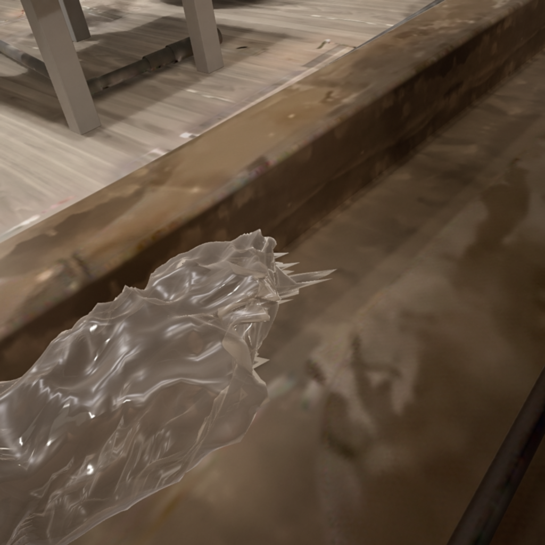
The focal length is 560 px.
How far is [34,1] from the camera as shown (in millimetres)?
782

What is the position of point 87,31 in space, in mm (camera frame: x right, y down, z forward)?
(-440, -573, 1336)

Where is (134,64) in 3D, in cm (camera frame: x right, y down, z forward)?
(-26.1, -39.3, 106.3)

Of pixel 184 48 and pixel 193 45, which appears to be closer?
pixel 193 45

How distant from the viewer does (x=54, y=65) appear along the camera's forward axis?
83.7 cm

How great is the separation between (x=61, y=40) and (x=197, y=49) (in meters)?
0.277

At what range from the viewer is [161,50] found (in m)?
1.087

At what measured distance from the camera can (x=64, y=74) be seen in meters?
0.851

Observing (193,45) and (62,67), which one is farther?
(193,45)

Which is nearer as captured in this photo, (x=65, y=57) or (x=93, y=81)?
(x=65, y=57)

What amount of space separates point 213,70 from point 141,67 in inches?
5.49

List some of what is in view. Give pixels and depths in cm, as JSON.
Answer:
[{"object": "clear plastic wrap", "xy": [65, 469], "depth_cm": 24.2}]

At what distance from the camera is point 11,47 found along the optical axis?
4.134 ft

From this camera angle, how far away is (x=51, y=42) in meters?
0.820

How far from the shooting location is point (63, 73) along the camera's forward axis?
0.849 meters

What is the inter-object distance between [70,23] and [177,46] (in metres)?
0.374

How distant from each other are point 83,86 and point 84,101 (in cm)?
2.3

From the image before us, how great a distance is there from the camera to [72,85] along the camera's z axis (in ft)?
2.843
